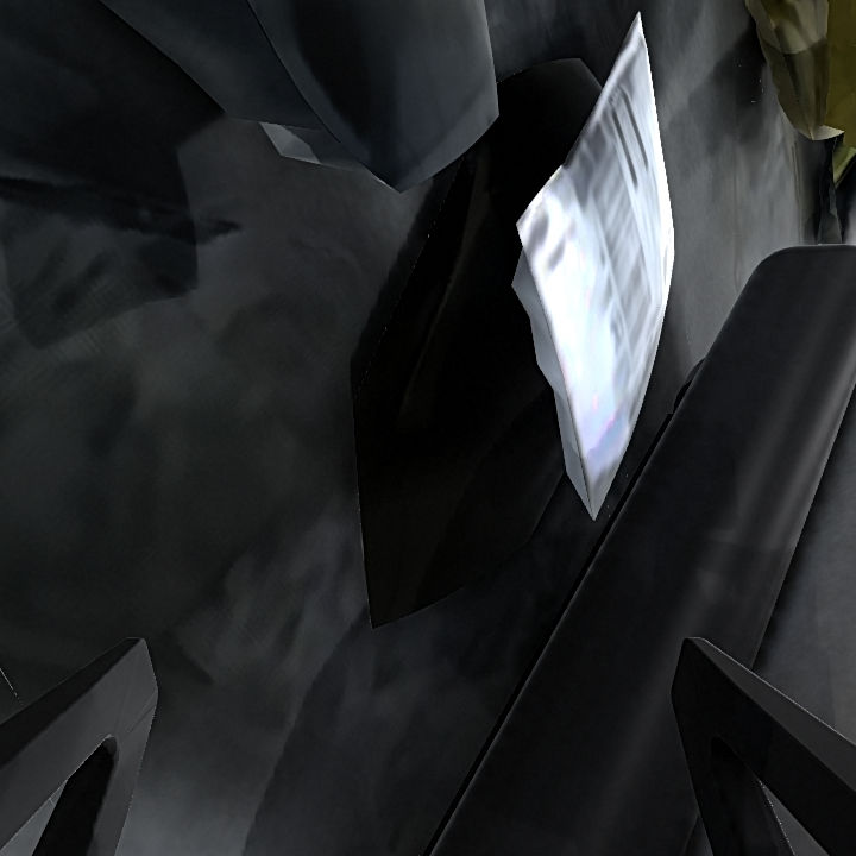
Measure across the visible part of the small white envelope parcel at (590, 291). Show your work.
Actual size ≈ 15.1 cm
Opposite edges: (575, 489), (607, 77)
Apparent size = √((607 - 575)² + (489 - 77)²) = 413 px
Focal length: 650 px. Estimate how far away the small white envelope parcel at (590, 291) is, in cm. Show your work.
Distance from the camera = focal length × actual size / apparent size = 650 × 15.1 / 413 = 23.8 cm
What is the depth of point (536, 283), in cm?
18.9
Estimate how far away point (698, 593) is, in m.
0.236
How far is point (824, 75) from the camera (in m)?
0.435
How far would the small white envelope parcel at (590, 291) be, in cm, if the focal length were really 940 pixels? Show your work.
Distance from the camera = focal length × actual size / apparent size = 940 × 15.1 / 413 = 34.4 cm
